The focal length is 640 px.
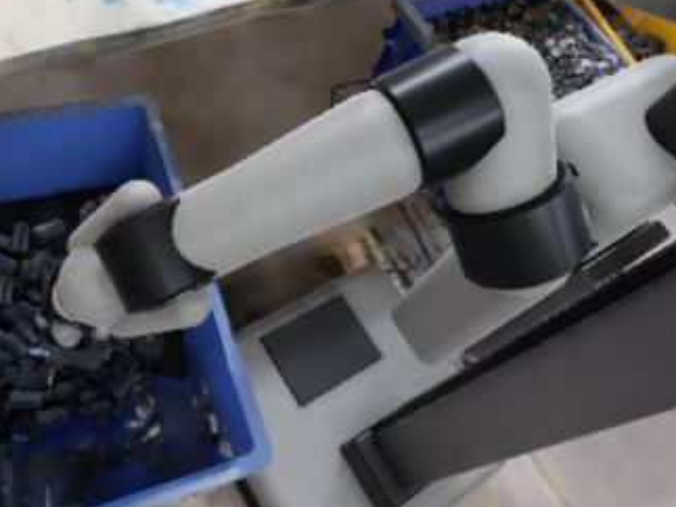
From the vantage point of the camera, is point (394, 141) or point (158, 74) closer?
point (394, 141)

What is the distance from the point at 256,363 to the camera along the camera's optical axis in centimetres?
121.4

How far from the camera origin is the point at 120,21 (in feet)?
2.537

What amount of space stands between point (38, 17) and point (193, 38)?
3.547 feet

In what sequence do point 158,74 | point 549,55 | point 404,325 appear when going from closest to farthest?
1. point 404,325
2. point 549,55
3. point 158,74

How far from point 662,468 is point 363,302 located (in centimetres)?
84.5

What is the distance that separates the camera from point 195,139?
1624 mm

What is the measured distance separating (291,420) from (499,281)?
0.785 meters

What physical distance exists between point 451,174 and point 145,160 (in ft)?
2.401

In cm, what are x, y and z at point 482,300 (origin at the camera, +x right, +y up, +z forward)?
(14.5, -4.7, 68.6)

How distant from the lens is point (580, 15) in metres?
1.338

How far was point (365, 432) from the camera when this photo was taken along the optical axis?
1138 mm

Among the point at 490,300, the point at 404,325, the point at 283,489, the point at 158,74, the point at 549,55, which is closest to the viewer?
the point at 490,300

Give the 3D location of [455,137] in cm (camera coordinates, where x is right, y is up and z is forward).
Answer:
(7.5, 7.6, 42.4)

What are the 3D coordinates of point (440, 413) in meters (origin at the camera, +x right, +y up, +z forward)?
(0.136, -0.215, 0.913)

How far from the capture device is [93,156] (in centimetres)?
100.0

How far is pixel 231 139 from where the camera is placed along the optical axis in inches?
65.26

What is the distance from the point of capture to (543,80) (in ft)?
1.436

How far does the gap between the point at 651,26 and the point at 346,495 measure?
1.329 meters

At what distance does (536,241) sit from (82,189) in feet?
2.753

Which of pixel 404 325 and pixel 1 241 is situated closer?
pixel 404 325

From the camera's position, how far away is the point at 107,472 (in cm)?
95.8

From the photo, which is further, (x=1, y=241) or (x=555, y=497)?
(x=555, y=497)
